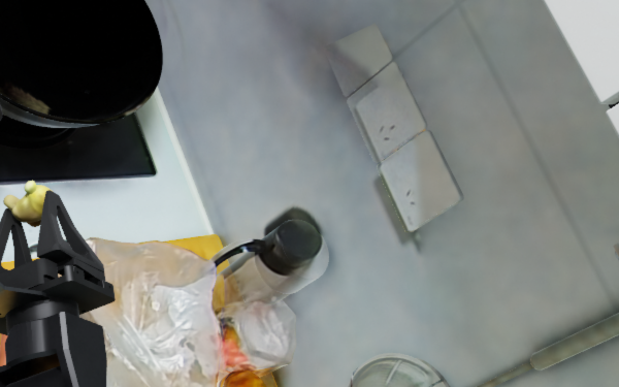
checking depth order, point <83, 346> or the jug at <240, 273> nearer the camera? Point <83, 346>.
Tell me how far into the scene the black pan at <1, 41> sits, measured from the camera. Approx. 107.6 centimetres.
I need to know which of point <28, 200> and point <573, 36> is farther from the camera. Point <28, 200>.
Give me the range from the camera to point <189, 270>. Approx. 102.8 centimetres.
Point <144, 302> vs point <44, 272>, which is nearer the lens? Point <44, 272>.
